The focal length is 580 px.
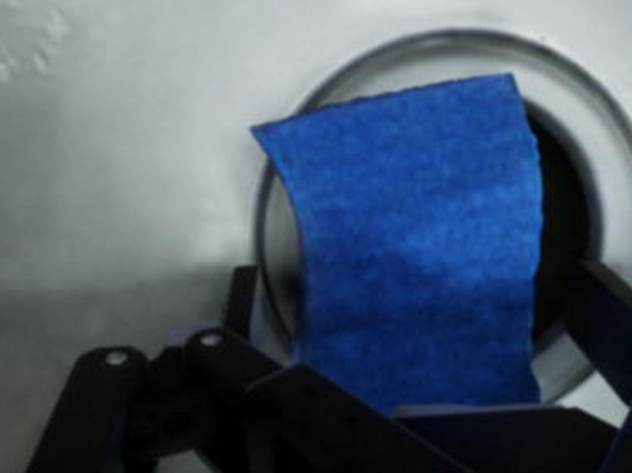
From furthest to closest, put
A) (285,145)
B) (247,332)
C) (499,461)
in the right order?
(285,145)
(247,332)
(499,461)

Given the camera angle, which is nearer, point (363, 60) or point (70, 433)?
point (70, 433)

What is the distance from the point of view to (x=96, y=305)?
0.166m

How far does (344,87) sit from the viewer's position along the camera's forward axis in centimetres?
16.6

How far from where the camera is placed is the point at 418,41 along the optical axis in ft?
0.542

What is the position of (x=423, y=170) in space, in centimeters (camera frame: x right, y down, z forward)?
(2.8, -1.7, 14.9)

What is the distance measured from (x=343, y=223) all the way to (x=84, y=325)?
0.083 m

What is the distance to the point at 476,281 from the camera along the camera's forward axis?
0.153 metres

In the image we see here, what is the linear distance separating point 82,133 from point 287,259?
68 millimetres

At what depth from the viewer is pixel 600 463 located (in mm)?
87

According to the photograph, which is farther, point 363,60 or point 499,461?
point 363,60

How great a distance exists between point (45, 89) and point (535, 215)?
13.6cm

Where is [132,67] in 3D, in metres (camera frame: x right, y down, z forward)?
(-0.051, -0.047, 0.157)

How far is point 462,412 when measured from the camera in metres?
0.100

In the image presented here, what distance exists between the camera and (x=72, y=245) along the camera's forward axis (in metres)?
0.163

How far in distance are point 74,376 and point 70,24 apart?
9.9 cm

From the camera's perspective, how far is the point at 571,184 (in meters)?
0.187

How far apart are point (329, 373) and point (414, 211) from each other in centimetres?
4.8

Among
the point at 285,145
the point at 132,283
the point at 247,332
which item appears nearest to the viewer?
the point at 247,332

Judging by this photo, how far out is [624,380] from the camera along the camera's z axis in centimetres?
13.5

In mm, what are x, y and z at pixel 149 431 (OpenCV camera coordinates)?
(-32, 38, 110)

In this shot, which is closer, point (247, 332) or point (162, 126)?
point (247, 332)

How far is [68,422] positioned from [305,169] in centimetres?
8.2
